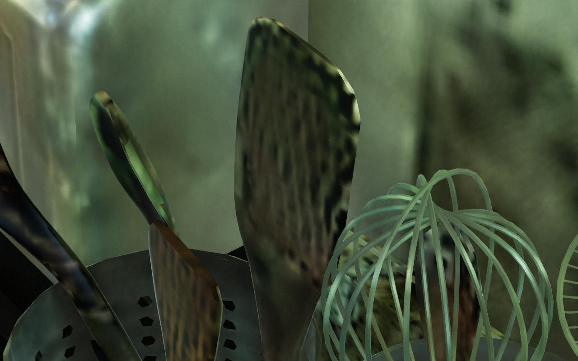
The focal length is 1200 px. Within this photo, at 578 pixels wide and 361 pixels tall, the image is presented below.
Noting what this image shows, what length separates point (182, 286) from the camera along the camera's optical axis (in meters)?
0.430

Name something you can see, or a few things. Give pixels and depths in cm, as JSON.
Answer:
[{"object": "dark pasta server", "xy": [109, 339], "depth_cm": 49.6}, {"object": "brown spatula", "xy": [295, 207], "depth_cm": 42.5}, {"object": "wooden spatula", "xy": [191, 299], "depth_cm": 42.5}, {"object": "whisk", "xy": [473, 216], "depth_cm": 36.0}, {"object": "dark green spoon", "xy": [134, 175], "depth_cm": 47.8}, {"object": "round wire strainer", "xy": [561, 313], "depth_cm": 43.6}]

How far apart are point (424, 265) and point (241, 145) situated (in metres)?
0.085

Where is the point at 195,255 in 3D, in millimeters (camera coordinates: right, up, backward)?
(-40, -32, -513)

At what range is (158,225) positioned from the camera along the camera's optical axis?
447 mm

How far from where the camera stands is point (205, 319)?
1.367 feet

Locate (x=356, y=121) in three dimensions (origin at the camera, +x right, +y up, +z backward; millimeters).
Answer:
(21, 19, -382)

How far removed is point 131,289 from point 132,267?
1.2cm

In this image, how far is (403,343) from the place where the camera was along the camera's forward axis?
13.59 inches

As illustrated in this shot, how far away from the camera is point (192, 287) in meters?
0.422

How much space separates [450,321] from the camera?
43.4cm

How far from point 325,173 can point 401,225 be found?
0.049 meters

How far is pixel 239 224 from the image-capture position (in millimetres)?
468

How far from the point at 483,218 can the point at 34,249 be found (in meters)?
0.197

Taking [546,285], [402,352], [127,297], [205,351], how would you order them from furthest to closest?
1. [127,297]
2. [402,352]
3. [205,351]
4. [546,285]

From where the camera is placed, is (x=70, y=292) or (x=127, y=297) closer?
(x=70, y=292)

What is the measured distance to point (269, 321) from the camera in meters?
0.459

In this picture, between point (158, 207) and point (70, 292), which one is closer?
point (158, 207)
